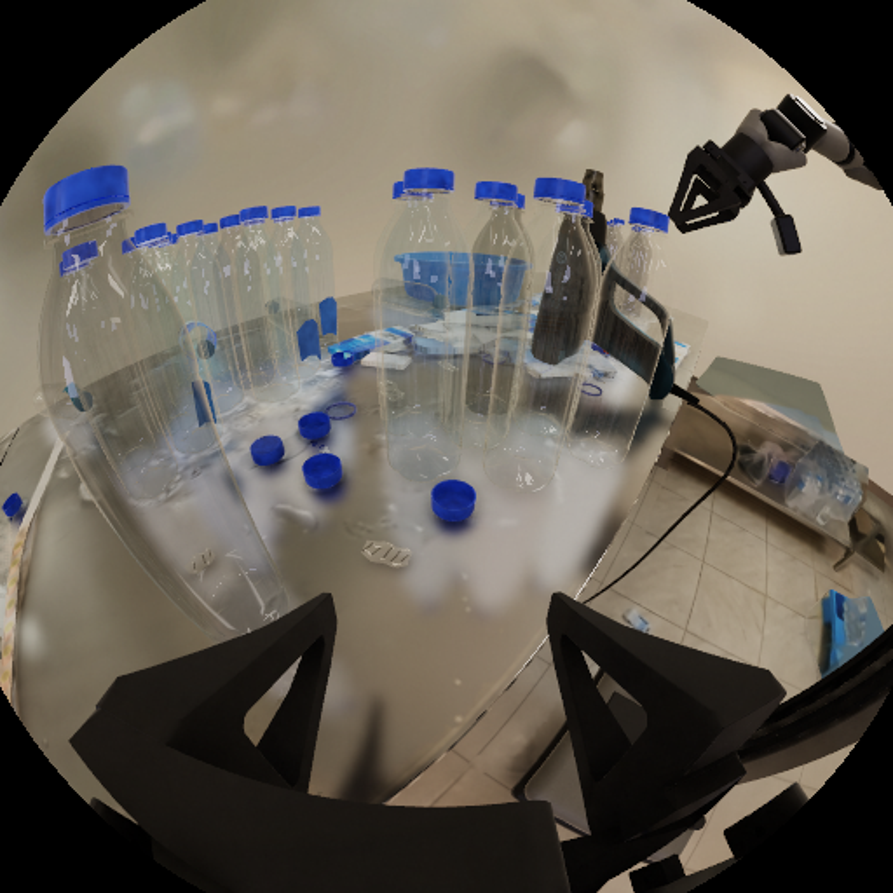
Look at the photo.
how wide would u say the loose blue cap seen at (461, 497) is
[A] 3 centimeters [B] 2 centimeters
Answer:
A
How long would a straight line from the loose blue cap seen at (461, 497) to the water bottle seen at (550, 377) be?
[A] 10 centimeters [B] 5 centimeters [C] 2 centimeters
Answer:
A
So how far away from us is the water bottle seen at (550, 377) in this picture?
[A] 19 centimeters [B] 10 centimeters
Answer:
A
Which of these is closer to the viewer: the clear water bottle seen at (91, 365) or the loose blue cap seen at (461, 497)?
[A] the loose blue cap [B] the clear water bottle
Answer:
B
